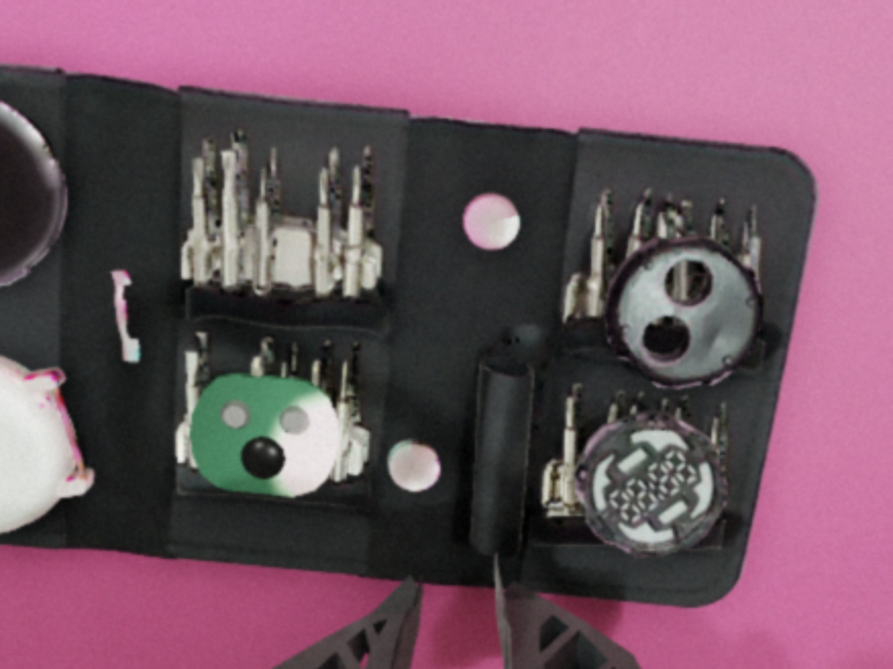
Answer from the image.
Prompt: In tool terms, how much left/right and up/down until the tool tip points at the green white circuit board at (247, 425)? [m]
Response: left: 0.046, then up: 0.023

Prompt: What's the distance from the claw tips to the round watch display disc at (620, 492)? [m] Just the number.
Response: 0.042

Prompt: Give me the fingertip distance to pixel (3, 84). [m] Just the number.
Response: 0.135

Prompt: Going 0.0097 meters along the direction the fingers point: short of the green white circuit board at (247, 425) still? Reply YES or NO.
Response: YES.

